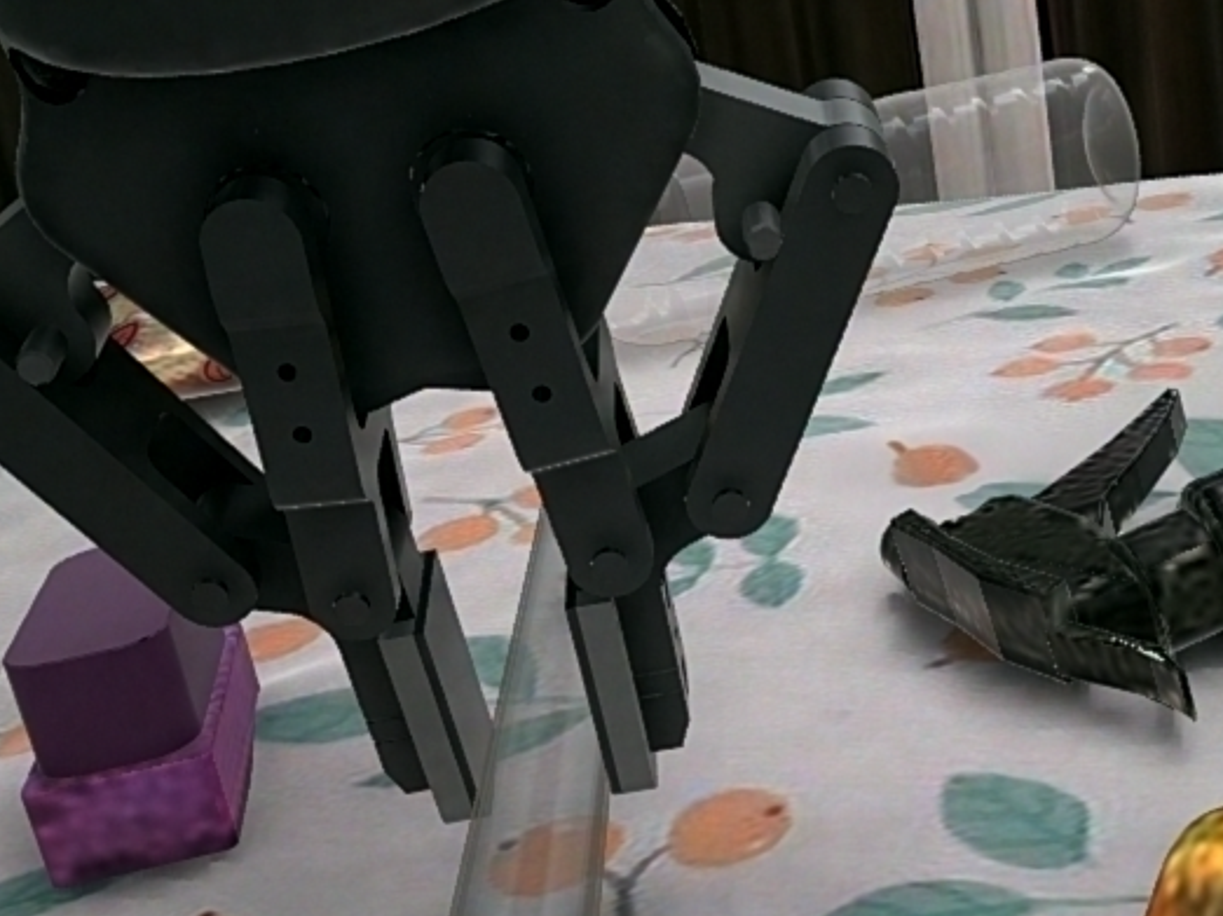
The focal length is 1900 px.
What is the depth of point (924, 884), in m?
0.288
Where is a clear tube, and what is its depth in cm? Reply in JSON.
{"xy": [530, 832], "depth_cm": 25.4}
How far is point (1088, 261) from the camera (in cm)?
63.1
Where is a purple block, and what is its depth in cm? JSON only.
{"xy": [146, 729], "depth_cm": 32.7}
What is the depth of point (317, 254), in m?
0.234
